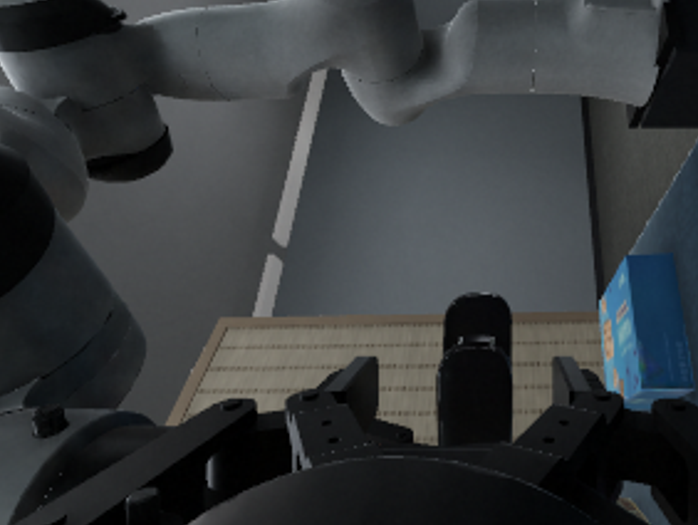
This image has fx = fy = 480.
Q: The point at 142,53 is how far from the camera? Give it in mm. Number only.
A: 620
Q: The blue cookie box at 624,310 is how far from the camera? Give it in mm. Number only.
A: 446
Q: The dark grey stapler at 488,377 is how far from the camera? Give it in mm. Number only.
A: 161
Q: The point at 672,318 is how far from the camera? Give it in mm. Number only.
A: 401
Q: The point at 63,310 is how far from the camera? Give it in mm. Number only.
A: 306
